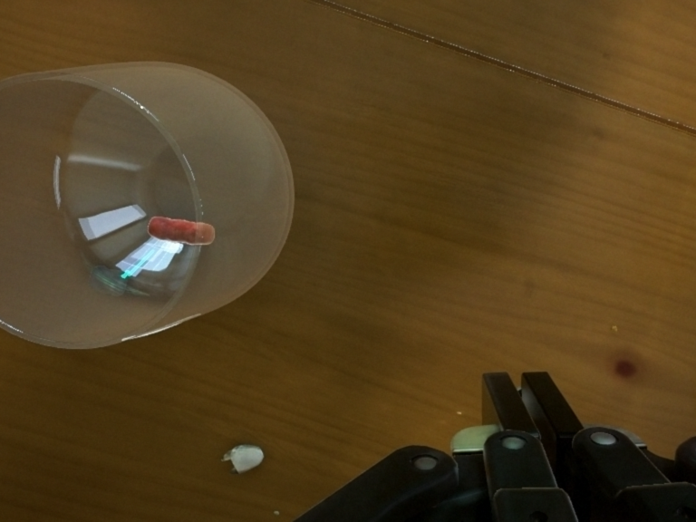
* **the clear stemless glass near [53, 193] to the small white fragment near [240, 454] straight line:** 14 cm
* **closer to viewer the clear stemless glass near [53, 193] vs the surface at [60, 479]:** The clear stemless glass near [53, 193]
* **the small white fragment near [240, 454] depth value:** 28 cm
